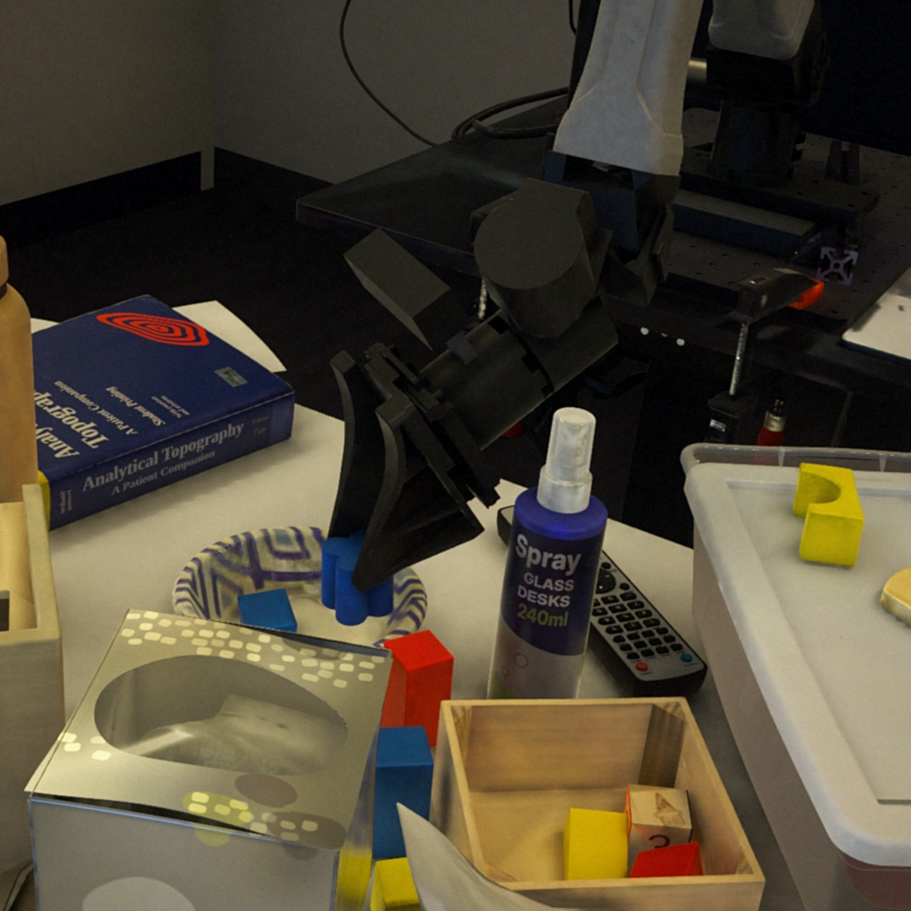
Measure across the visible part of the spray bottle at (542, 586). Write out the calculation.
Real span ≈ 5.1 cm
Edge pixels: (502, 580), (594, 594)
Apparent span = sqrt((594 - 502)^2 + (594 - 580)^2) = 93 px
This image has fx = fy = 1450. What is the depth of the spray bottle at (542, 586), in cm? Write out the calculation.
Distance from the camera = focal length * real span / apparent span = 1450 * 5.1 / 93 = 79.5 cm
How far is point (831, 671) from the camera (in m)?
0.710
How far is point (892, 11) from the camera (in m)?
1.362
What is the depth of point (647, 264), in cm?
81.7
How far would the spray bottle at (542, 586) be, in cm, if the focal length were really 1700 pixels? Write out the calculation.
Distance from the camera = focal length * real span / apparent span = 1700 * 5.1 / 93 = 93.2 cm
